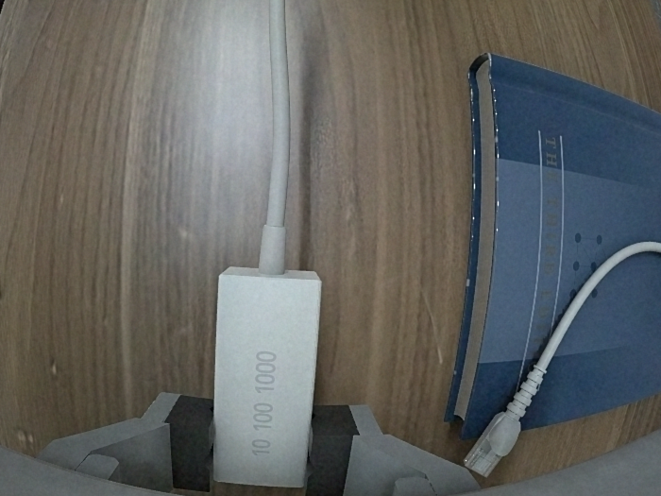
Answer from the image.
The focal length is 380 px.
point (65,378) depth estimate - 14 centimeters.
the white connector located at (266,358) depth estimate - 7 centimeters.
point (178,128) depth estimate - 14 centimeters.
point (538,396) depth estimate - 14 centimeters.
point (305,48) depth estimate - 15 centimeters.
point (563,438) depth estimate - 17 centimeters.
